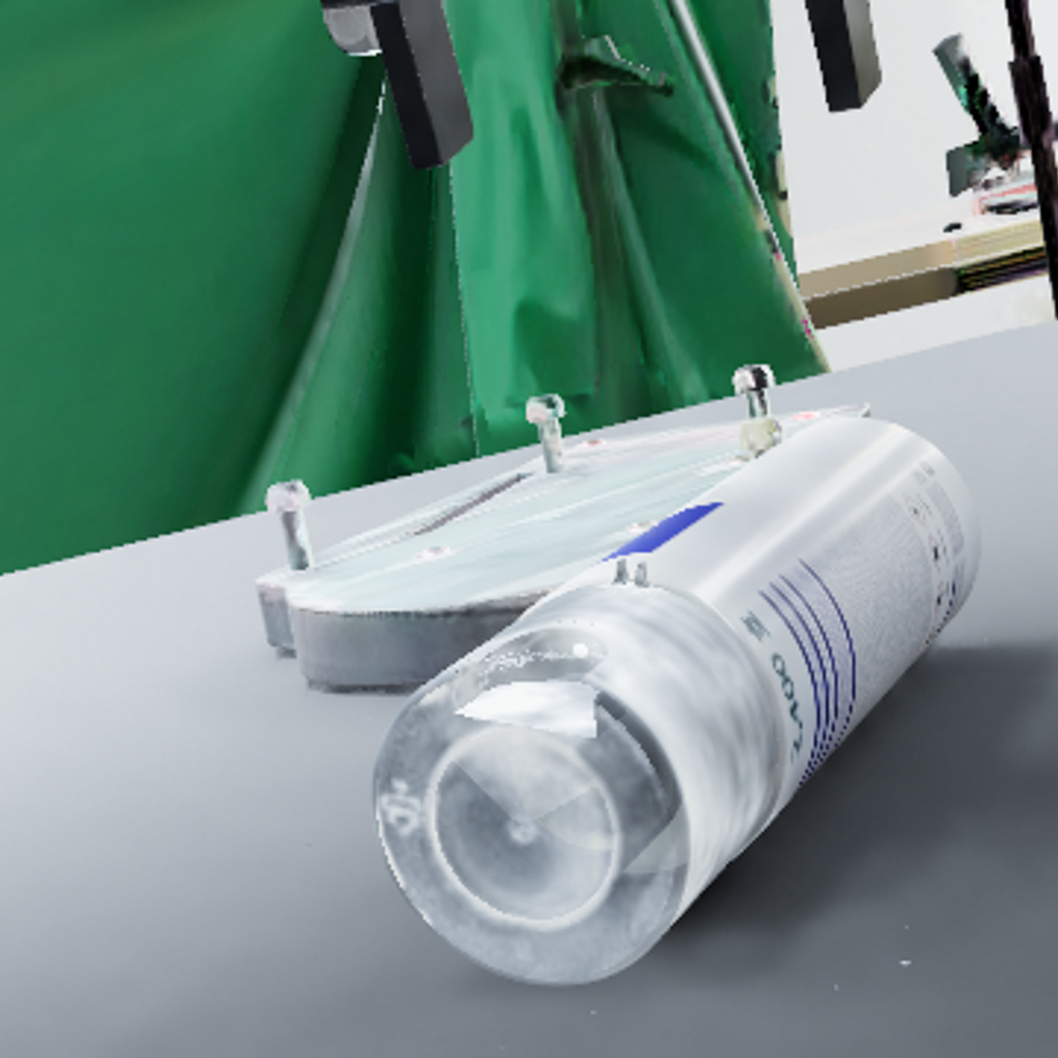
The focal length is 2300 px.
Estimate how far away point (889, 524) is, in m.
0.503
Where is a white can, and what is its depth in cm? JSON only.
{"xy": [815, 551], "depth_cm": 46.6}
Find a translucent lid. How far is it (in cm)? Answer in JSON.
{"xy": [583, 821], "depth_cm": 38.2}
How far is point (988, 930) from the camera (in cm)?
38.2
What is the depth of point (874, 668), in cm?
47.4
